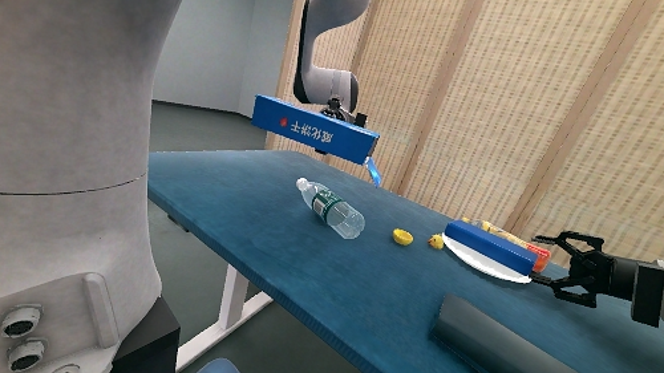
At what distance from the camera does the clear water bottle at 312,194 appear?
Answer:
55.7 cm
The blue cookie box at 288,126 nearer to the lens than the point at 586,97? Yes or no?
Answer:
yes
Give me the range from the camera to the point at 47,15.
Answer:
11.2 cm
